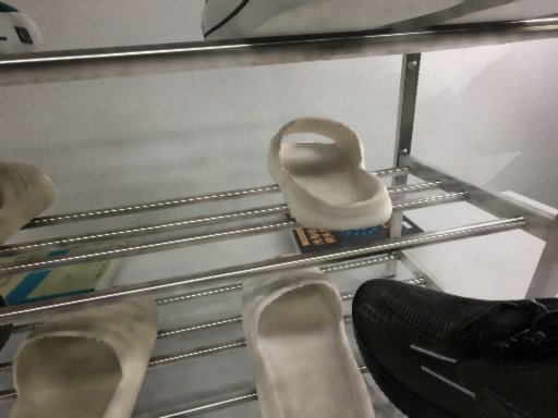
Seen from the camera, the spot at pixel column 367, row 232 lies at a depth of 58 cm.
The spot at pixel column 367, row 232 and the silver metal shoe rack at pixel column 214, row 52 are 50 cm apart.
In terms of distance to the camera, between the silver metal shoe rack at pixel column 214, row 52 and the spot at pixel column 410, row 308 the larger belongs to the spot at pixel column 410, row 308.
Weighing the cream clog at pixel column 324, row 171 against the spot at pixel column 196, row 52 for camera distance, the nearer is the spot at pixel column 196, row 52.
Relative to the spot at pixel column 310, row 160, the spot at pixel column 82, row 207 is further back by 21 cm.
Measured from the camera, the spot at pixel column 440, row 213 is 69 cm away.
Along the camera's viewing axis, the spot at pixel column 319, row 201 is 22 cm out.
